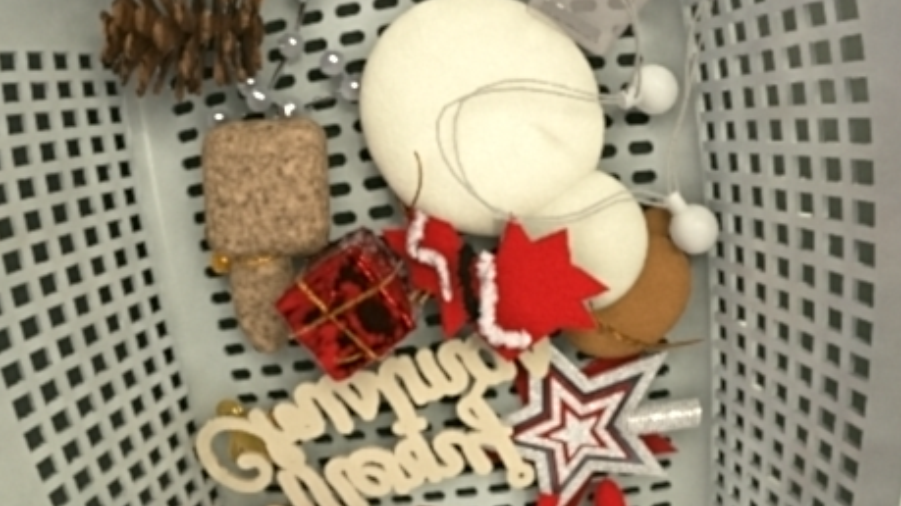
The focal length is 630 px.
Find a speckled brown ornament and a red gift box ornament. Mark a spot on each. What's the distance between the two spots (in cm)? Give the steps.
Speckled brown ornament: at (240, 169), depth ≈ 19.1 cm
Red gift box ornament: at (336, 314), depth ≈ 18.9 cm
Gap across the image ≈ 5.9 cm
Depth gap = 19.1 - 18.9 = 0.2 cm
Straight-line distance = sqrt(gap across the image^2 + depth gap^2) = sqrt(5.9^2 + 0.2^2) = 5.9 cm
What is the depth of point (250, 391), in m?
0.239
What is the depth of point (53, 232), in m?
0.168
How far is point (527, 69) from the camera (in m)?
0.182
